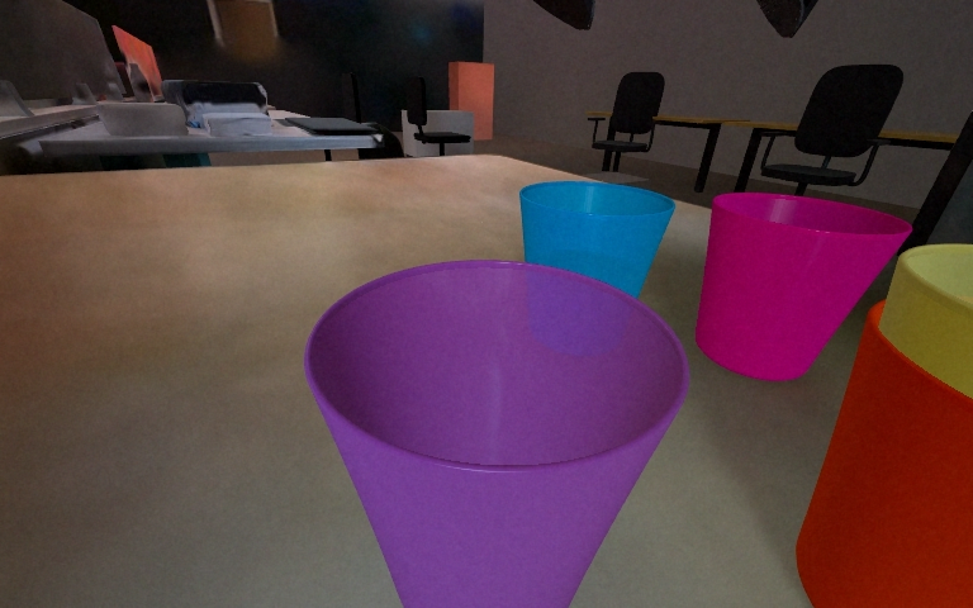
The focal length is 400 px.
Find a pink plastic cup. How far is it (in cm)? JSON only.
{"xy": [800, 272], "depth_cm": 17.6}
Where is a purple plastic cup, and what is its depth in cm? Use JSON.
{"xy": [485, 441], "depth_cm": 14.6}
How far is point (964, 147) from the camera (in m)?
0.429
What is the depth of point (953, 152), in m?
0.436
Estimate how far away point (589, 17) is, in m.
0.183
